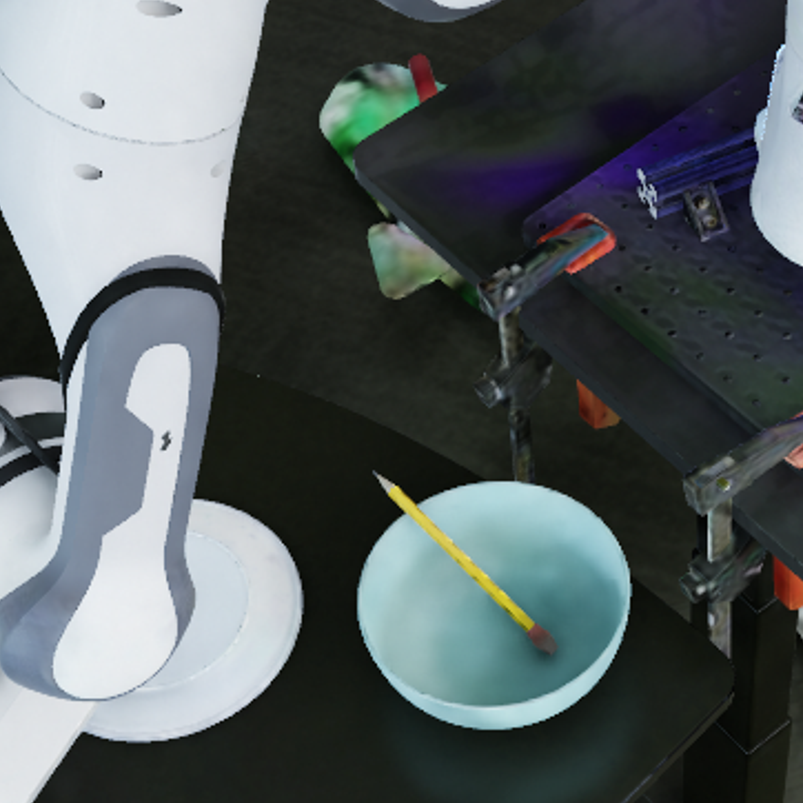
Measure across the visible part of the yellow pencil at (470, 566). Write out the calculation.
Physical size ~ 16.3 cm
Edges: (373, 470), (554, 650)
Apparent size = sqrt((554 - 373)**2 + (650 - 470)**2) = 255 px
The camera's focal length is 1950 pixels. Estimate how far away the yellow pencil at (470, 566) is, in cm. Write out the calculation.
Distance from the camera = focal length * physical size / apparent size = 1950 * 16.3 / 255 = 124.6 cm
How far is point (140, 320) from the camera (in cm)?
83.8
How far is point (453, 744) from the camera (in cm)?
123.0
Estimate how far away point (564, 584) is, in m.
1.28
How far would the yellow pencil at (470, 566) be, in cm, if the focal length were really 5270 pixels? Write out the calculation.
Distance from the camera = focal length * physical size / apparent size = 5270 * 16.3 / 255 = 336.9 cm
